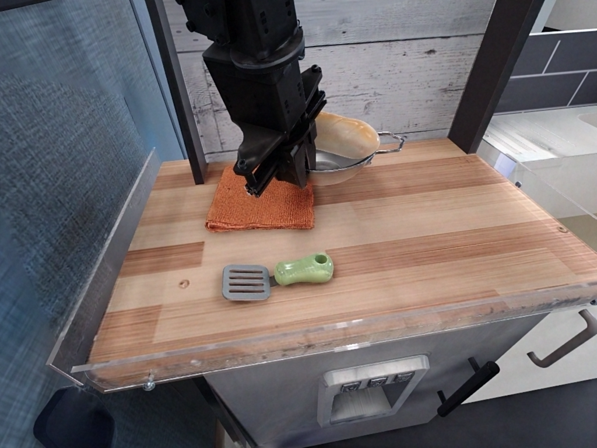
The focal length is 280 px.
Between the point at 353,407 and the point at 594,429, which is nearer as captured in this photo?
the point at 353,407

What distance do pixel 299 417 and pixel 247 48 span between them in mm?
435

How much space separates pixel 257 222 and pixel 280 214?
0.077ft

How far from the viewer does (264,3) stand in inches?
4.79

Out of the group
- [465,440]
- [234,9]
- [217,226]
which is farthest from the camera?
[465,440]

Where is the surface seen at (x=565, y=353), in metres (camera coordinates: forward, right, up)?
(0.361, 0.338, -0.164)

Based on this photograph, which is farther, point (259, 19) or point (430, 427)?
point (430, 427)

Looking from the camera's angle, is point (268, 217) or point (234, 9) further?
point (268, 217)

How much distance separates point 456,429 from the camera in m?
0.58

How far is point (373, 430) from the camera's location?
0.54 metres

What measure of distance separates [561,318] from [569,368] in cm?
29.0

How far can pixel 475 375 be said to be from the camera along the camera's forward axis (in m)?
0.32

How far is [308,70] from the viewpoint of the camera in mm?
203

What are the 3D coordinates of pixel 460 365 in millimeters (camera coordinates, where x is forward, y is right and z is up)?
(343, 195, -170)

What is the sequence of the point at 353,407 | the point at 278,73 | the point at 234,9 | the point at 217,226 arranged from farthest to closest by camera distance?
the point at 353,407 → the point at 217,226 → the point at 278,73 → the point at 234,9

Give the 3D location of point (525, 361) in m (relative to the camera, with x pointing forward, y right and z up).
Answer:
(0.446, 0.356, -0.216)

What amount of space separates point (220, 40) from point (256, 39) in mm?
17

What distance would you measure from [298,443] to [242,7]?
2.034ft

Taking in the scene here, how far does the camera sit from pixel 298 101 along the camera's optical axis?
0.17 m

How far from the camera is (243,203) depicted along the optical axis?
284 millimetres

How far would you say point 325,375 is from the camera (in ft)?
0.94

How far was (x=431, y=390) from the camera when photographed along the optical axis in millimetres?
401

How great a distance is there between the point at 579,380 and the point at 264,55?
2.842ft
